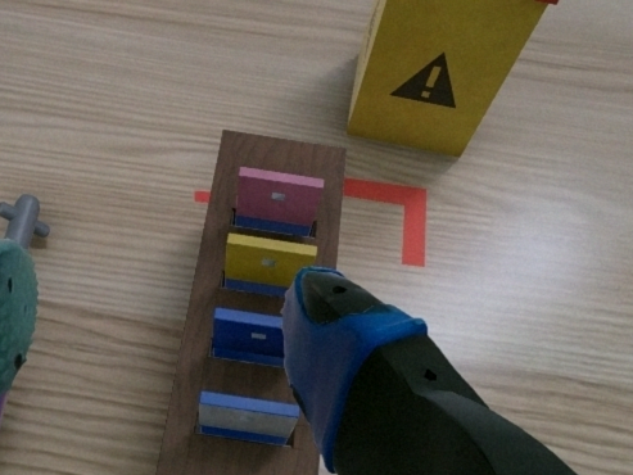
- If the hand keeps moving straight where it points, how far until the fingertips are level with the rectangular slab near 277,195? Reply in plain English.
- Roughly 8.0 centimeters ahead of the tips.
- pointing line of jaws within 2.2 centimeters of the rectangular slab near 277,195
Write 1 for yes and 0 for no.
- 0
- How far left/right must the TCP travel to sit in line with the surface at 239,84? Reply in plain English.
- 0.9 centimeters right.
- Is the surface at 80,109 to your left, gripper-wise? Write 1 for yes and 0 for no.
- 1
